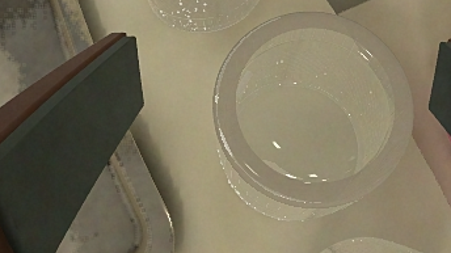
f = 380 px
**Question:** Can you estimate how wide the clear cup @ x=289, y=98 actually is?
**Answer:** 68 millimeters

